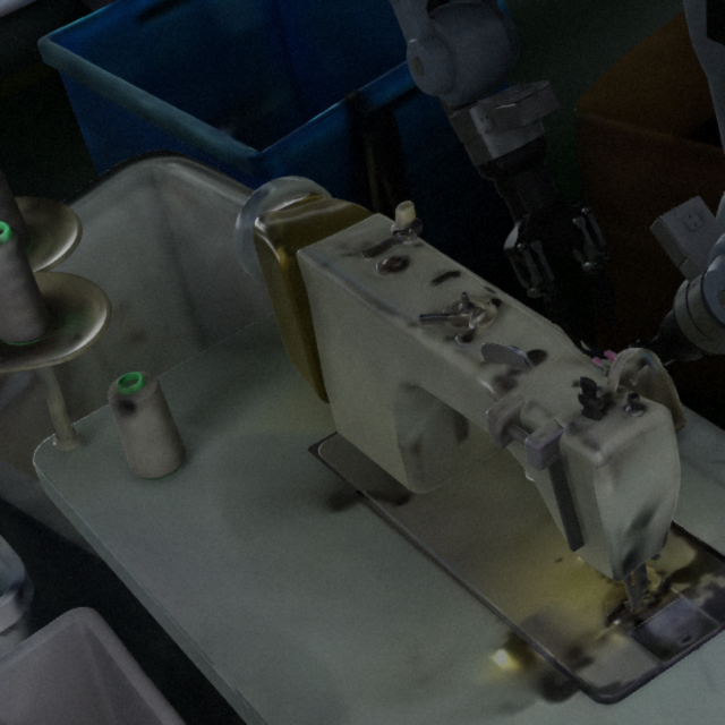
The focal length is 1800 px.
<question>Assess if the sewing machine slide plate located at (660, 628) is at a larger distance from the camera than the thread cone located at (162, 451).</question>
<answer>Nope.</answer>
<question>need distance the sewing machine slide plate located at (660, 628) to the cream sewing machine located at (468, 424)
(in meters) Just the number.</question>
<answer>0.30</answer>
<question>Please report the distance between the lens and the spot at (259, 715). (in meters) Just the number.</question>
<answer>1.54</answer>
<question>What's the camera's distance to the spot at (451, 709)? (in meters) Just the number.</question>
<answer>1.49</answer>
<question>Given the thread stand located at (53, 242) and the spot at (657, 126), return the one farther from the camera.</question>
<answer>spot at (657, 126)</answer>
